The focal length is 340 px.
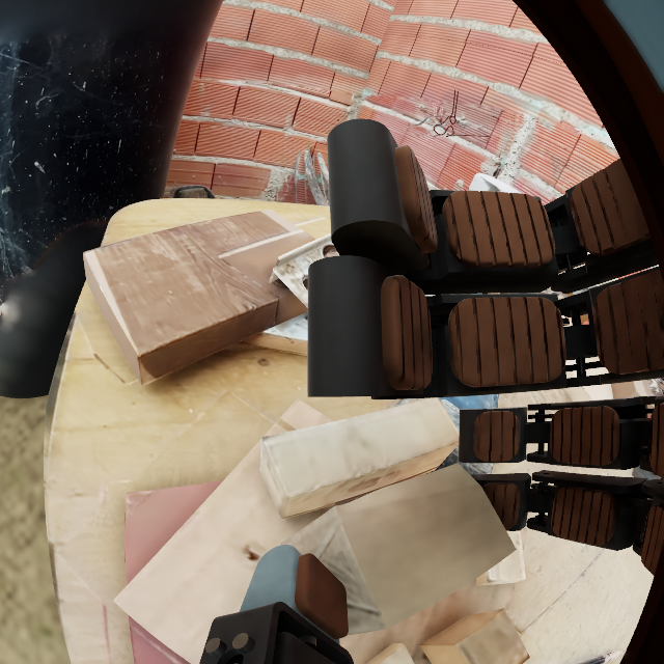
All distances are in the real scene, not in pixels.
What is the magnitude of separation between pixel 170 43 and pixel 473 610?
0.920 m

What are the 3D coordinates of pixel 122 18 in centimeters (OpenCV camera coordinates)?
(-37.1, -55.7, 34.7)

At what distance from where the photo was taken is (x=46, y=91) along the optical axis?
1.121 ft

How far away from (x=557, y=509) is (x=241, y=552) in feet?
0.383

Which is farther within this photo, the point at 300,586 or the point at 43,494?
the point at 43,494

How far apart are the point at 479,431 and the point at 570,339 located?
54 mm

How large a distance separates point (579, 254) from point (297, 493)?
0.371 feet

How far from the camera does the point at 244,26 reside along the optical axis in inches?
43.60

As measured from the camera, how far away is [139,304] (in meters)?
0.190

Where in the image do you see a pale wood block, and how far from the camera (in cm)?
[403,440], 13.8 cm

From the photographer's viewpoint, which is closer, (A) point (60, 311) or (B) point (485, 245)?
(B) point (485, 245)

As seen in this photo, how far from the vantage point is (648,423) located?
0.212 feet

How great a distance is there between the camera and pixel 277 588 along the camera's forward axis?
6.2cm

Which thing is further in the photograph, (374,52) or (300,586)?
(374,52)

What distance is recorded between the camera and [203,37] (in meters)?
0.606

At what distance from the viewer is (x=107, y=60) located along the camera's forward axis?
393 mm

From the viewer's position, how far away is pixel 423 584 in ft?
0.236

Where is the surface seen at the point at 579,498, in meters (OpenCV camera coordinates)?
(0.077, 0.052, 0.079)
